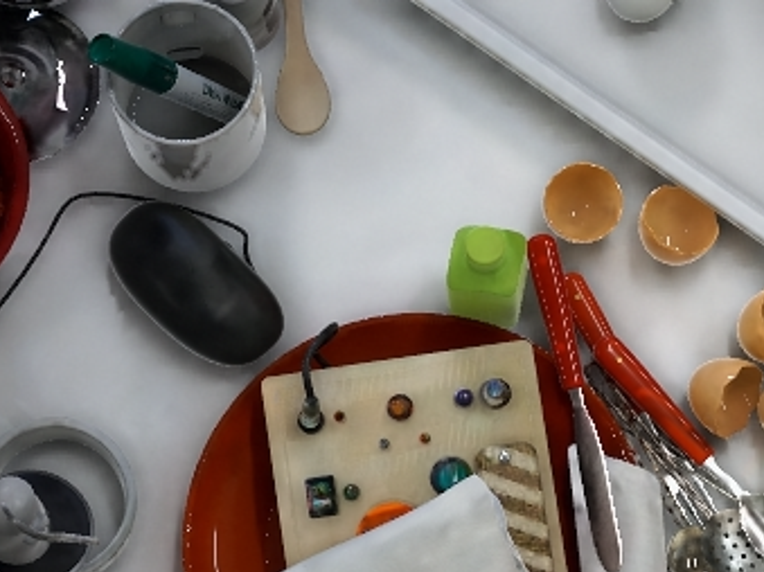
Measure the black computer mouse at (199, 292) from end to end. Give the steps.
Actual span ≈ 11.1 cm
Opposite edges: (123, 216), (263, 355)
Span in pixels = √((263 − 123)² + (355 − 216)²) = 197 px
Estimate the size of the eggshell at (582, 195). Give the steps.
Actual span ≈ 4.5 cm
Opposite edges: (582, 162), (582, 242)
Span in pixels = 242 − 162 = 80 px
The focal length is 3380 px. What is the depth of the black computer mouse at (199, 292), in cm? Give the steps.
Distance = focal length × actual span ÷ span in pixels = 3380 × 11.1 ÷ 197 = 190.4 cm
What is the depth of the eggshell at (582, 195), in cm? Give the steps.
Distance = focal length × actual span ÷ span in pixels = 3380 × 4.5 ÷ 80 = 190.1 cm
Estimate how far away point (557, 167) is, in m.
1.918
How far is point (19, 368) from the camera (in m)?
1.881
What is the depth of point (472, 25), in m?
1.898
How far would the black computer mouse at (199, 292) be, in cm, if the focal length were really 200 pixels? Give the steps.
Distance = focal length × actual span ÷ span in pixels = 200 × 11.1 ÷ 197 = 11.3 cm
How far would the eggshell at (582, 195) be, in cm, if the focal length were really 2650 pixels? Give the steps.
Distance = focal length × actual span ÷ span in pixels = 2650 × 4.5 ÷ 80 = 149.1 cm
